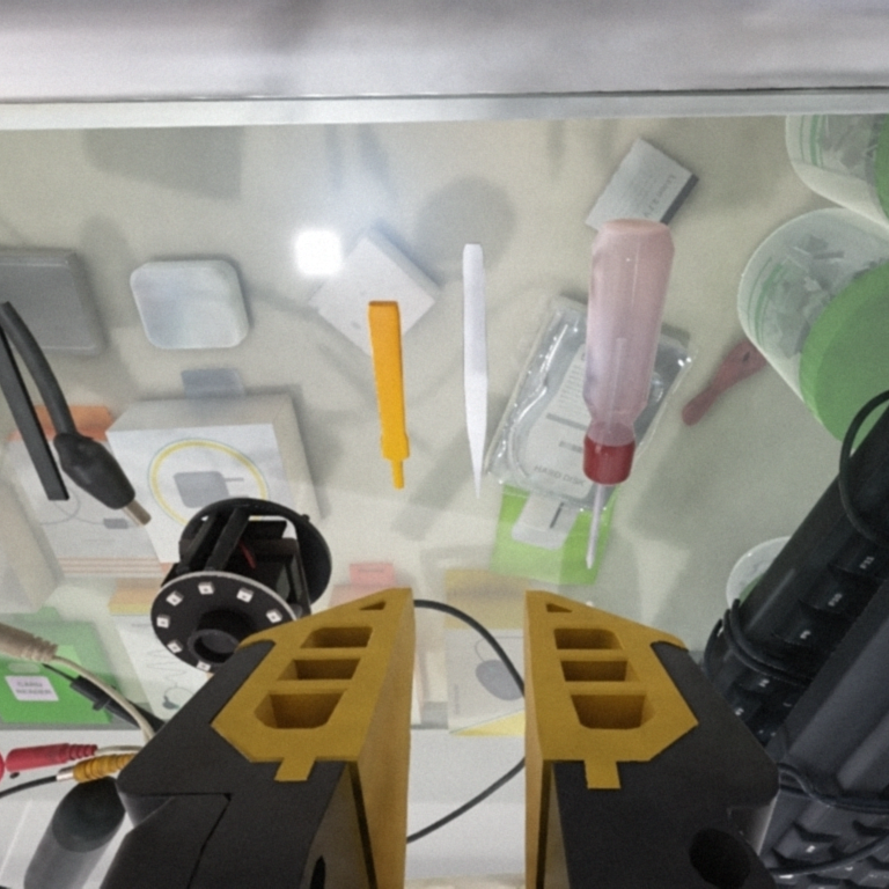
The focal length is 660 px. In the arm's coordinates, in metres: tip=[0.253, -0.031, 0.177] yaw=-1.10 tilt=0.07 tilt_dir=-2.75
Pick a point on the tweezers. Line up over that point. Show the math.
Tweezers: at (474, 262)
Spot straight below the gripper: (478, 417)
Offset right in the image ≈ -0.001 m
Offset up in the image ≈ 0.050 m
Image right, in the arm's axes = (cos(yaw), sin(yaw)) = (cos(-1.10), sin(-1.10)) = (0.454, -0.891)
Image up, in the arm's axes = (-sin(yaw), cos(yaw)) = (0.891, 0.454)
Move = offset right * image right + offset up * image up = -0.001 * (0.454, -0.891) + 0.050 * (0.891, 0.454) = (0.044, 0.024) m
New position = tip + move = (0.253, -0.031) + (0.044, 0.024) = (0.297, -0.007) m
Length of the move = sqrt(0.044^2 + 0.024^2) = 0.050 m
Lined up to begin with (within 0.02 m)? 0.050 >= 0.02, so no
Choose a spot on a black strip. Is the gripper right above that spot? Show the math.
Black strip: at (21, 401)
Spot straight below the gripper: (478, 417)
Offset right in the image ≈ -0.153 m
Offset up in the image ≈ 0.002 m
Image right, in the arm's axes = (cos(yaw), sin(yaw)) = (cos(-1.10), sin(-1.10)) = (0.454, -0.891)
Image up, in the arm's axes = (-sin(yaw), cos(yaw)) = (0.891, 0.454)
Move = offset right * image right + offset up * image up = -0.153 * (0.454, -0.891) + 0.002 * (0.891, 0.454) = (-0.068, 0.137) m
New position = tip + move = (0.253, -0.031) + (-0.068, 0.137) = (0.185, 0.106) m
Length of the move = sqrt((-0.068)^2 + 0.137^2) = 0.153 m
Lined up (within 0.02 m)? 0.153 >= 0.02, so no
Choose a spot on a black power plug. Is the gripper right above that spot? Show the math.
Black power plug: at (105, 480)
Spot straight below the gripper: (478, 417)
Offset right in the image ≈ -0.128 m
Offset up in the image ≈ -0.024 m
Image right, in the arm's axes = (cos(yaw), sin(yaw)) = (cos(-1.10), sin(-1.10)) = (0.454, -0.891)
Image up, in the arm's axes = (-sin(yaw), cos(yaw)) = (0.891, 0.454)
Move = offset right * image right + offset up * image up = -0.128 * (0.454, -0.891) + (-0.024) * (0.891, 0.454) = (-0.079, 0.103) m
New position = tip + move = (0.253, -0.031) + (-0.079, 0.103) = (0.174, 0.072) m
Length of the move = sqrt((-0.079)^2 + 0.103^2) = 0.130 m
Lined up (within 0.02 m)? 0.130 >= 0.02, so no
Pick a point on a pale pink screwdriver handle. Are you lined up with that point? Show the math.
Pale pink screwdriver handle: at (622, 243)
Spot straight below the gripper: (478, 417)
Offset right in the image ≈ 0.039 m
Offset up in the image ≈ 0.060 m
Image right, in the arm's axes = (cos(yaw), sin(yaw)) = (cos(-1.10), sin(-1.10)) = (0.454, -0.891)
Image up, in the arm's axes = (-sin(yaw), cos(yaw)) = (0.891, 0.454)
Move = offset right * image right + offset up * image up = 0.039 * (0.454, -0.891) + 0.060 * (0.891, 0.454) = (0.071, -0.008) m
New position = tip + move = (0.253, -0.031) + (0.071, -0.008) = (0.324, -0.039) m
Length of the move = sqrt(0.071^2 + (-0.008)^2) = 0.071 m
Lined up (within 0.02 m)? 0.071 >= 0.02, so no
